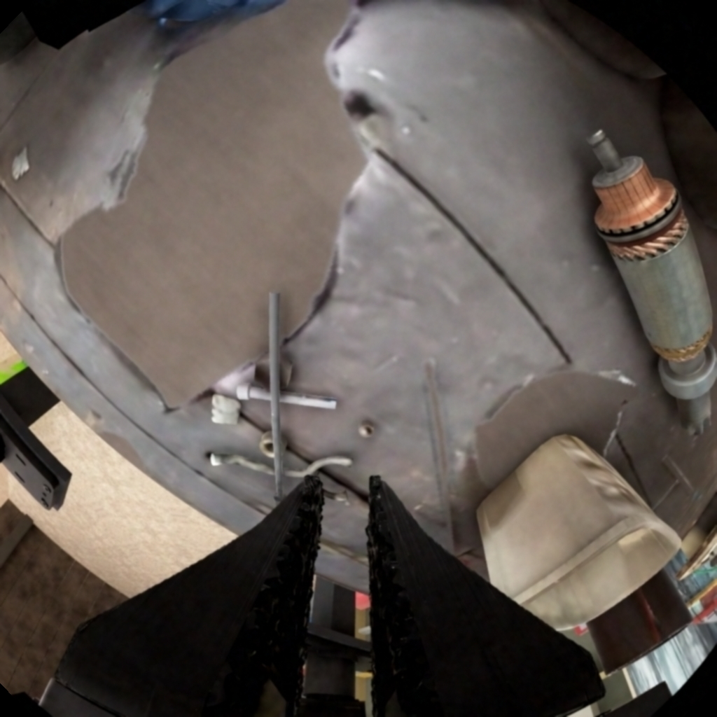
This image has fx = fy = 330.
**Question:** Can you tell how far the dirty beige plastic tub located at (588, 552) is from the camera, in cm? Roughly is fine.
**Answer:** 10 cm.

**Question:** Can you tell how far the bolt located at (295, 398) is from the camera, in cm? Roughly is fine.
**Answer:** 16 cm.

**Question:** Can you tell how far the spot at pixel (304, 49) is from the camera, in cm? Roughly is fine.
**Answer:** 10 cm.

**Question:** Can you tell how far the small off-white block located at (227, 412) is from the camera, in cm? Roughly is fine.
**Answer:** 16 cm.

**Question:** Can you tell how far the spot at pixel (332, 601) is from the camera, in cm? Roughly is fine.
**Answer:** 35 cm.

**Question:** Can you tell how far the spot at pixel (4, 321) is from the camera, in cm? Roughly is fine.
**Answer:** 15 cm.

